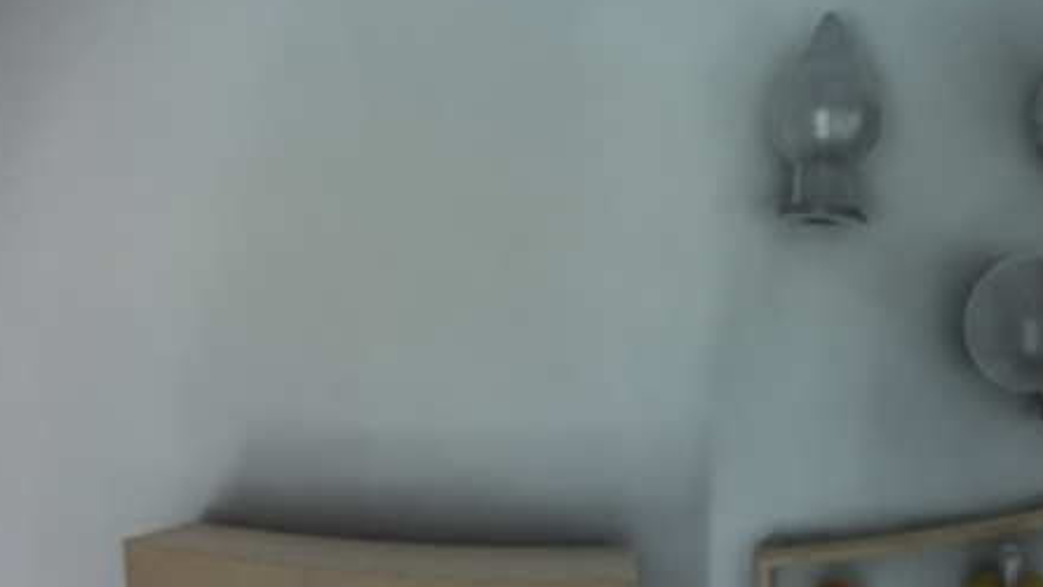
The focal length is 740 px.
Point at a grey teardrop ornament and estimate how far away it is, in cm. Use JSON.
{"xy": [839, 137], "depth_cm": 19.6}
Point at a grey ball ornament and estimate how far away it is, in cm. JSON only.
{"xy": [1015, 334], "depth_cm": 17.9}
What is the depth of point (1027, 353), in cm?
17.8
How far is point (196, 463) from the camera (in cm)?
20.1
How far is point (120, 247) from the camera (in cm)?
21.7
